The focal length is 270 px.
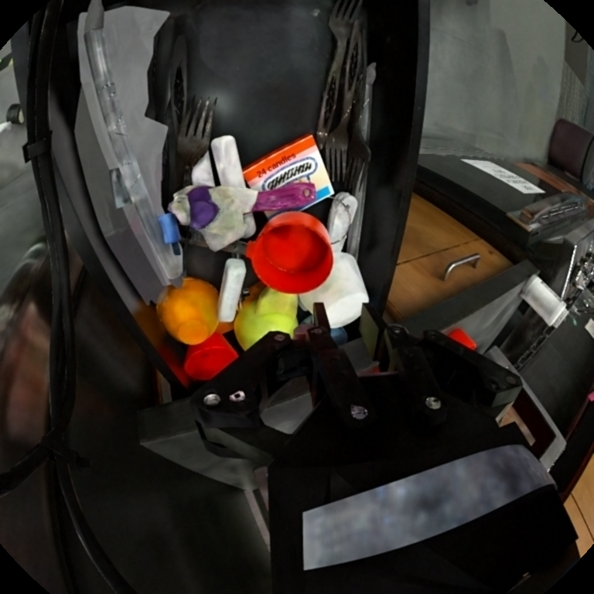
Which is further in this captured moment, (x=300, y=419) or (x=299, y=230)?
(x=300, y=419)

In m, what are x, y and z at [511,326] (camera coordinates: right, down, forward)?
(0.514, 0.069, 0.490)

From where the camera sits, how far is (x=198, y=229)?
18.7cm

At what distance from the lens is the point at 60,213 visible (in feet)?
0.257

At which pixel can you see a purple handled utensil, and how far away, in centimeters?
(240,203), 20.5 centimeters

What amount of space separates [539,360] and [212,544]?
1.398 m

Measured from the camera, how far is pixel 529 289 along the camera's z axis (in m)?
0.351

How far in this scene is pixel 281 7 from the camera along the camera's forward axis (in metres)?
0.121

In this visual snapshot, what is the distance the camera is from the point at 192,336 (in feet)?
0.821

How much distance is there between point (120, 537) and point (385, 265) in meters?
0.347

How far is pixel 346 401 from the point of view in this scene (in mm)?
77

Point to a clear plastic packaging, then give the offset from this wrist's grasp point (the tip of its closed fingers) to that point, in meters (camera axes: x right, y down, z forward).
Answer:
[107, 109], offset (-0.148, -0.129, -0.067)

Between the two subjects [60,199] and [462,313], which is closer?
[60,199]

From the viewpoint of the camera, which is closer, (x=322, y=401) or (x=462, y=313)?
(x=322, y=401)

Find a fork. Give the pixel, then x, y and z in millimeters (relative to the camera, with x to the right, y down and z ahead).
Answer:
[340, 138], at (43, -155, 225)

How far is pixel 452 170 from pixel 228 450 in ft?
2.703

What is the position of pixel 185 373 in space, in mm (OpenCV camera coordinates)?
(-139, 96, 302)

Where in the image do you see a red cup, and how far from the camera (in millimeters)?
(307,257), 267 millimeters

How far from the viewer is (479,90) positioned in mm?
892

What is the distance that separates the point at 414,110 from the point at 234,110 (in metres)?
0.146

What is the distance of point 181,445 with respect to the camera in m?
0.238
